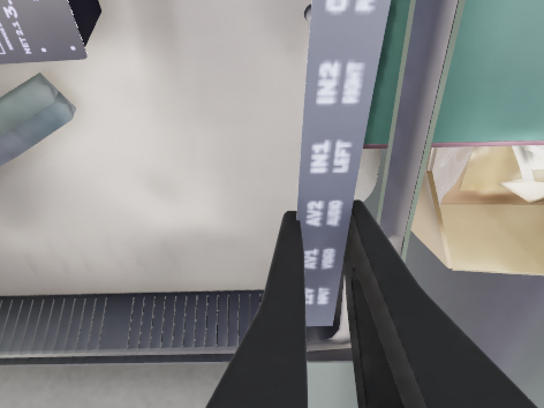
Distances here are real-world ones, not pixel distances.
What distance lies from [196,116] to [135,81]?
2.5 cm

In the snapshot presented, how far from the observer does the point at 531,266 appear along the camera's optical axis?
0.735 m

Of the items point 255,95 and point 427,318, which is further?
point 255,95

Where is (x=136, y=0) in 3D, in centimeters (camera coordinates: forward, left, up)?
(15.5, 4.0, 6.0)

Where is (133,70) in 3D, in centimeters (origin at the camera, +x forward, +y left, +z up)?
(17.4, 4.5, 4.4)

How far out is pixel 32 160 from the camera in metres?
0.204

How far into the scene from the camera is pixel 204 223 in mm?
235

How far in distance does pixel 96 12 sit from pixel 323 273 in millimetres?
97

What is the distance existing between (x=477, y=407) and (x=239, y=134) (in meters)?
0.137

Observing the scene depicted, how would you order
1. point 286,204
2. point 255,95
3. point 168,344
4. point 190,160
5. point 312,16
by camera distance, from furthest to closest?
point 168,344
point 286,204
point 190,160
point 255,95
point 312,16

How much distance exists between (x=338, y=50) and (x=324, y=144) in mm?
22

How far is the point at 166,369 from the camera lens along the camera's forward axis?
284mm

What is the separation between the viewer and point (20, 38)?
0.139 metres

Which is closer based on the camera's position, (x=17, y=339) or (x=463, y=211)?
(x=17, y=339)

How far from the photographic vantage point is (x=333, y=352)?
0.866ft

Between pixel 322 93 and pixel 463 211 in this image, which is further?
pixel 463 211

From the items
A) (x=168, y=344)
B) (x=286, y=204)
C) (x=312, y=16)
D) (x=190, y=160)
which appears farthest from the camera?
(x=168, y=344)

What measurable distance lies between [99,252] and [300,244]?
6.27 inches

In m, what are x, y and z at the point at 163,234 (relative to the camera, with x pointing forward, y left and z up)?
(0.240, 0.048, -0.013)

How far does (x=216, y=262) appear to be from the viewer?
0.842 ft

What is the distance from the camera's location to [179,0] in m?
0.155

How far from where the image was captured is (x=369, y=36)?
0.281 ft

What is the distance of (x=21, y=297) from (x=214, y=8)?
19.0 cm
